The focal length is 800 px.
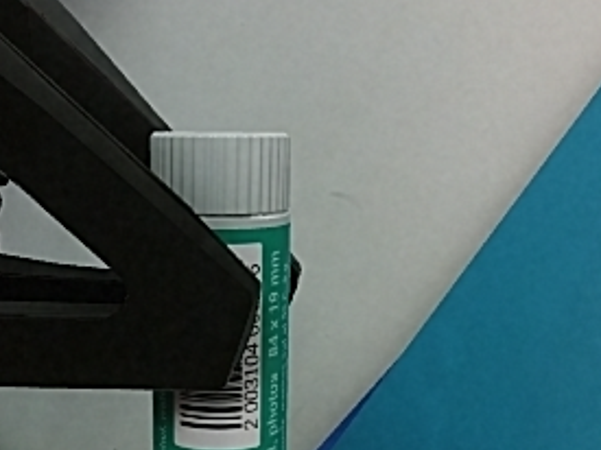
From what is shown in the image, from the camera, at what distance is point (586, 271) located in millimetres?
281

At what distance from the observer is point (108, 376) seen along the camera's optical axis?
99mm

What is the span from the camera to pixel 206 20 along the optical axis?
0.412 metres

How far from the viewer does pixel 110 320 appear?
0.097 m

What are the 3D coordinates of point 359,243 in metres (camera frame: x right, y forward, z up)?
(0.024, 0.343, -0.008)

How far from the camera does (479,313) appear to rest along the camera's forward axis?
0.974 feet

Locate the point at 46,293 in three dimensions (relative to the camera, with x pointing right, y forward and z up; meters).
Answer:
(-0.042, 0.129, -0.011)

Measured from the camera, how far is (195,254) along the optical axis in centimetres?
9.6

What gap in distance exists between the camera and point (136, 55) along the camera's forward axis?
42.9cm

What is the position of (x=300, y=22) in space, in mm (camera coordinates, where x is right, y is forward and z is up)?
(-1, 384, 94)

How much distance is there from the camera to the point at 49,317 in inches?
3.85

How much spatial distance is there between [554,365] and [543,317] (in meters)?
0.017

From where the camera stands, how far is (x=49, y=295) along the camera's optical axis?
0.423 feet

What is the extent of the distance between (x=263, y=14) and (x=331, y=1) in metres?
0.036

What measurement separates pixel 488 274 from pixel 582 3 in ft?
0.371
